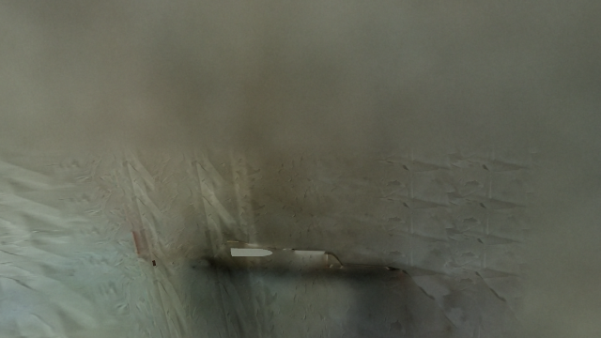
How far does the light grey strip @ x=245, y=251 lie from the point of view of this shot? Answer in feet. A rough figure will do. Use a full sentence.
In this image, the depth of the light grey strip @ x=245, y=251 is roughly 7ft.
For this image, determine the depth of the spot at x=249, y=250. Answer in feet. A rough figure will do. Use a full sentence.
The distance between the lens and the spot at x=249, y=250 is 7ft.
Tell me if the spot at x=267, y=250 is beyond 3.9ft from the camera.
Yep.
depth from camera for the spot at x=254, y=249
Answer in feet. A rough figure will do. Use a full sentence.
The spot at x=254, y=249 has a depth from the camera of 7ft.
